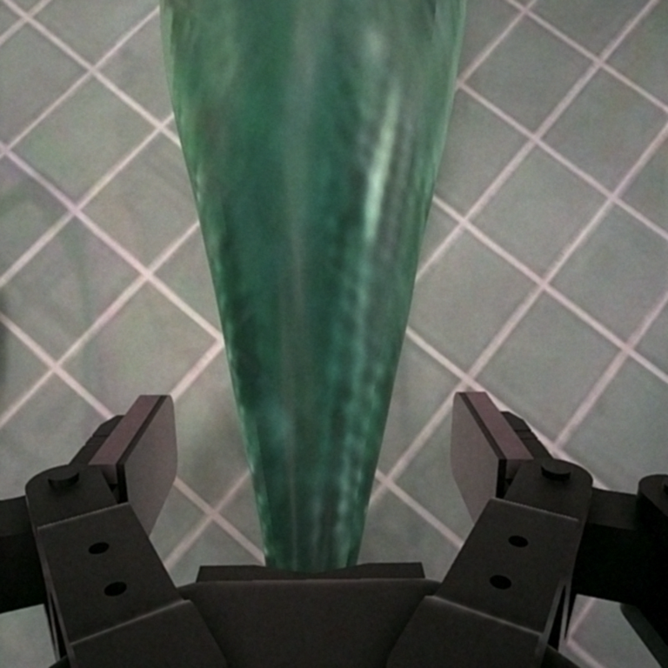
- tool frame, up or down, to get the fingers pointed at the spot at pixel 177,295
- up
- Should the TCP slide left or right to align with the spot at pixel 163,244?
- left
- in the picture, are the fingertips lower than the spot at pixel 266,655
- no
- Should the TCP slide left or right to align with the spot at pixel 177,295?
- left
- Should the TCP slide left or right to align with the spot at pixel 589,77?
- right
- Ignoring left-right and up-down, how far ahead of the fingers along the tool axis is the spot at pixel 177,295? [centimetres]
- 8.8 centimetres
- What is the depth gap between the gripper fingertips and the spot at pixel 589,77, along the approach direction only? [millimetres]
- 134 millimetres
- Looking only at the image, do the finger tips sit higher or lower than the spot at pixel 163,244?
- lower
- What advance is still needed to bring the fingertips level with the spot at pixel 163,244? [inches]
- 3.8 inches
